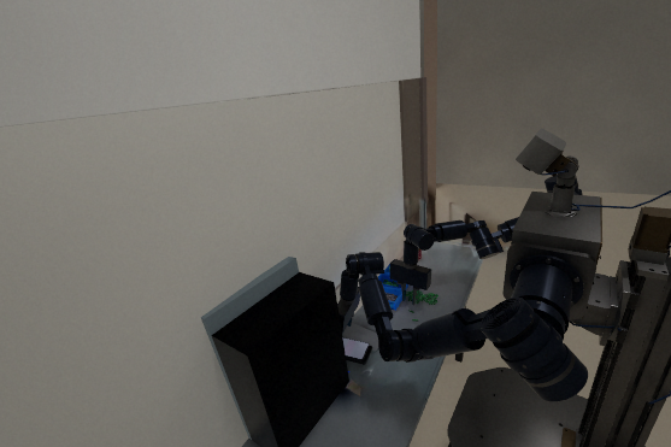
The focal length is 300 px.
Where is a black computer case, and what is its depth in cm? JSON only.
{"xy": [283, 390], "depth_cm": 75.5}
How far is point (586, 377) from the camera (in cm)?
48.8
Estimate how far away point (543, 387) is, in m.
0.498
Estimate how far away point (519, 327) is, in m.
0.496
